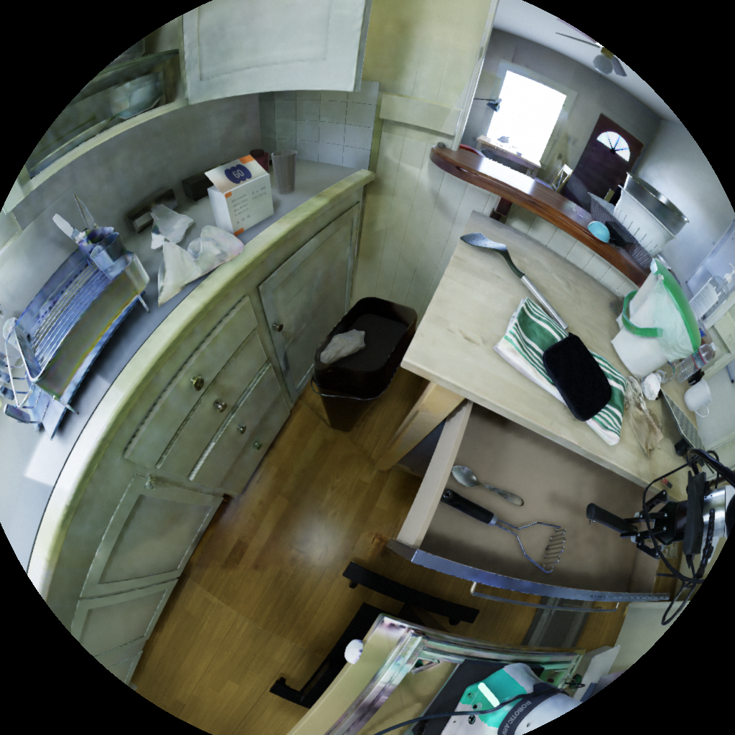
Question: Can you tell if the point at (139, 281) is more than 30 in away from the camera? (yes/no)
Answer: no

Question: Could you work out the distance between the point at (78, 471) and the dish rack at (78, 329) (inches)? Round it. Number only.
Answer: 9

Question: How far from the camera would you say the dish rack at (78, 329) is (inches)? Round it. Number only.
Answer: 10

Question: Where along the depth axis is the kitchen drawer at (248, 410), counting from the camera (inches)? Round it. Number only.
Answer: 33

